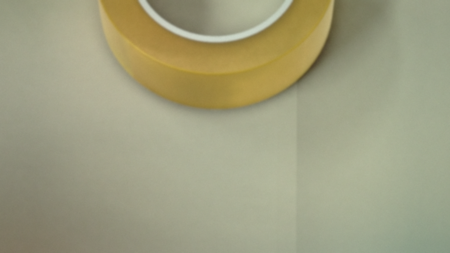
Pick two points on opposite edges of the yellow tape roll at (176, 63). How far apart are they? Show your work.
Physical size ~ 9.5 cm
Edge pixels: (114, 54), (318, 54)
Size in the image = 318 - 114 = 204 px
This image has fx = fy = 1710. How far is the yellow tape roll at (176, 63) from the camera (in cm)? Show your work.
Distance = focal length * physical size / size in the image = 1710 * 9.5 / 204 = 79.6 cm
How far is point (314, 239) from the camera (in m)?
0.78
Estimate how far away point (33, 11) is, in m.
0.82
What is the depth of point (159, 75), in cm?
78.3
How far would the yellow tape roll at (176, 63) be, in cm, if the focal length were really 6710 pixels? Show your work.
Distance = focal length * physical size / size in the image = 6710 * 9.5 / 204 = 312.5 cm
